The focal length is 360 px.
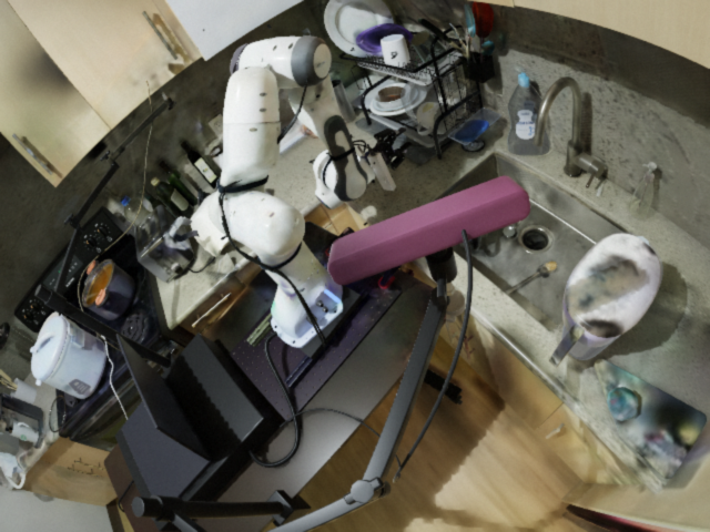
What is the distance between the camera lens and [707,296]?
23.14 inches

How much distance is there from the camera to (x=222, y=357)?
97.2 centimetres

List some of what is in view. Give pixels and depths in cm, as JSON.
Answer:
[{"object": "dark open case", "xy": [160, 449], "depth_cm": 79.1}, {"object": "white rice cooker", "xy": [67, 346], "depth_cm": 95.3}, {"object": "pitcher", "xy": [625, 293], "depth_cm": 46.2}, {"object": "dark bottle", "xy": [195, 156], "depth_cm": 141.6}]

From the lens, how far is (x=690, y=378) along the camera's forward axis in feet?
1.723

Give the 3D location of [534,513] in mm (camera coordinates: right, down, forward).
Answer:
(745, 1031, 1112)

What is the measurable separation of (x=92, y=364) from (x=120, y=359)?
115 millimetres

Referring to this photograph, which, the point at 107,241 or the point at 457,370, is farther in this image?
the point at 457,370

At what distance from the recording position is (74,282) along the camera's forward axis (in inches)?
50.83

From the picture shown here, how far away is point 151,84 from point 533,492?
2.113m

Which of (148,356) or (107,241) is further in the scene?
(107,241)

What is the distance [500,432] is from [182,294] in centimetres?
143.6

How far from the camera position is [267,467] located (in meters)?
0.765

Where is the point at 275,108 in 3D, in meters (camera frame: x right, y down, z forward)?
(-0.144, -0.287, 0.598)

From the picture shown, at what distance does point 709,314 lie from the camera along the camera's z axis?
0.566m

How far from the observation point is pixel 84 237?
1.247 metres

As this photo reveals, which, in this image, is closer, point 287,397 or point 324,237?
point 287,397

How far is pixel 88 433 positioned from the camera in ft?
3.534

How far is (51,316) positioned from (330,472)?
5.067 feet
